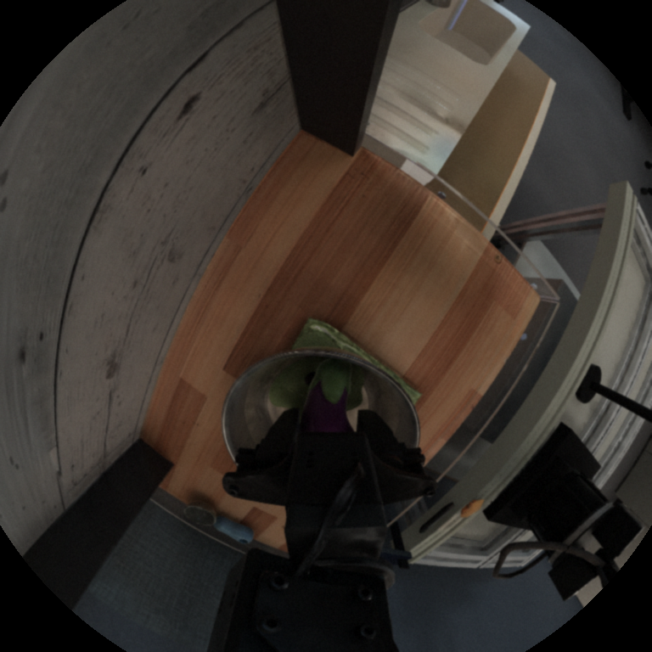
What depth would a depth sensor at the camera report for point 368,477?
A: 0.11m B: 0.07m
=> B
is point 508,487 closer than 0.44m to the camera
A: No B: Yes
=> B
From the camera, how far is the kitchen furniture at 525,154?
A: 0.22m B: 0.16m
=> A
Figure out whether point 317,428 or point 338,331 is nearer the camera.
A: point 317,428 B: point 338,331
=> A
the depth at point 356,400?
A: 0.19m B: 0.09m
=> A
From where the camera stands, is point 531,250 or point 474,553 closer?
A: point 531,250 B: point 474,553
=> B
